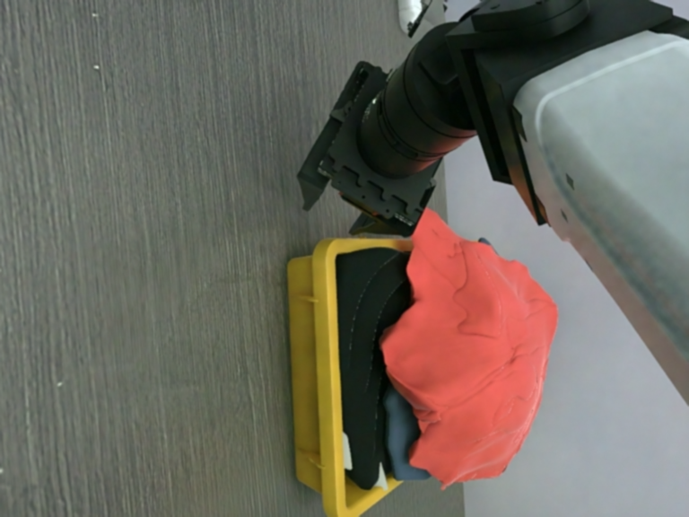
please estimate depth for the red garment at (463, 290)
Report lengths in m. Just the number.
Answer: 0.469
Report the point-to-point distance between the yellow bin at (313, 270) and the red garment at (463, 290). Report lengths in m. Just the number.
Answer: 0.150
The spot at pixel (353, 33) is how far from the spot at pixel (495, 2)? Report lengths in m. Just the number.
Answer: 0.405
Guess how far the spot at pixel (90, 340) is from the lens. Report lengths in m. Just the number.
Answer: 0.316
What's the range from the camera to the spot at pixel (495, 2)? Report lengths in m. Just the number.
Answer: 0.200
Need depth of the spot at pixel (3, 162) from the camera. Report lengths in m. Just the number.
Answer: 0.281
Please report the distance between the lens and the yellow bin at (313, 270). Report lengths in m. Just the number.
Answer: 0.421
